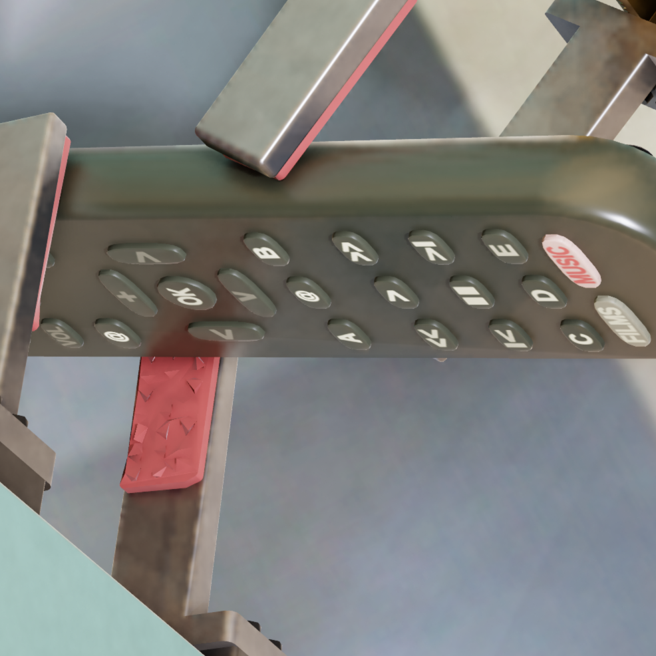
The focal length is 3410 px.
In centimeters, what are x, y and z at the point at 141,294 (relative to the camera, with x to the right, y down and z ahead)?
(-3.4, -0.6, 61.2)

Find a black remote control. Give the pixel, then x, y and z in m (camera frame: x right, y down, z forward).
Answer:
(344,290), at (0.003, -0.006, 0.589)

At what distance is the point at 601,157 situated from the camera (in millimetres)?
546

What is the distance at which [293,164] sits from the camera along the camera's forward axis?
1.877 ft

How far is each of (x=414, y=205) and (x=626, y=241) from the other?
0.04 meters

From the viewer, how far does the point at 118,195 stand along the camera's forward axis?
23.19 inches

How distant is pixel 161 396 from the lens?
0.64 metres

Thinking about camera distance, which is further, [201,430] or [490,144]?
[201,430]

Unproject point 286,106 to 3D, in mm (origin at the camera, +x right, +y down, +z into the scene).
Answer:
(-7, -37, 569)

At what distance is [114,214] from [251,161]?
0.03 m

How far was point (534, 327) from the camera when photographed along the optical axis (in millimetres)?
581

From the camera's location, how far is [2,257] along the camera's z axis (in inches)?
22.92

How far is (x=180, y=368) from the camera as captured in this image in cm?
63.6

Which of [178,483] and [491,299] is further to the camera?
[178,483]

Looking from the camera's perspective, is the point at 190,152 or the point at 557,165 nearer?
the point at 557,165

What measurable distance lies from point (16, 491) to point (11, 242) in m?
0.05

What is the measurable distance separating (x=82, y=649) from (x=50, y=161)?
0.09m

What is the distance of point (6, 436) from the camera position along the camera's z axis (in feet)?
1.80
